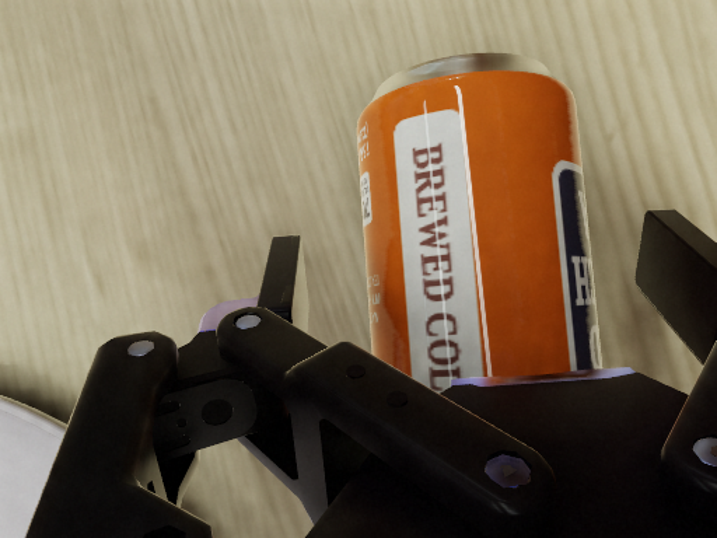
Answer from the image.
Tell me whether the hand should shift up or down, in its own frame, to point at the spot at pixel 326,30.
up
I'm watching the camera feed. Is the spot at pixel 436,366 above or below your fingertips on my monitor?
below
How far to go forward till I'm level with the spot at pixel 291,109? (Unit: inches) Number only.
1.8
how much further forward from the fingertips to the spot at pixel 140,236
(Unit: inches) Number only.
1.1
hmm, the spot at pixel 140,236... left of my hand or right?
left
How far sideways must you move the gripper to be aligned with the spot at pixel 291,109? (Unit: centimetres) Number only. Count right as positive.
-4.7
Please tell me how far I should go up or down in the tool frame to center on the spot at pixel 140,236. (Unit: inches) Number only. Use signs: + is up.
-0.4
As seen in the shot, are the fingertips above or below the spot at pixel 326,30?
below
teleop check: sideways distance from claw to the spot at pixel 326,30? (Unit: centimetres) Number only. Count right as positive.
-3.6
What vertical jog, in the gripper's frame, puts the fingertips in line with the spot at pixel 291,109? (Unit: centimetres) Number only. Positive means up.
2.4
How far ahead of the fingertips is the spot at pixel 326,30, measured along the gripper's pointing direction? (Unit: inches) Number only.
2.4
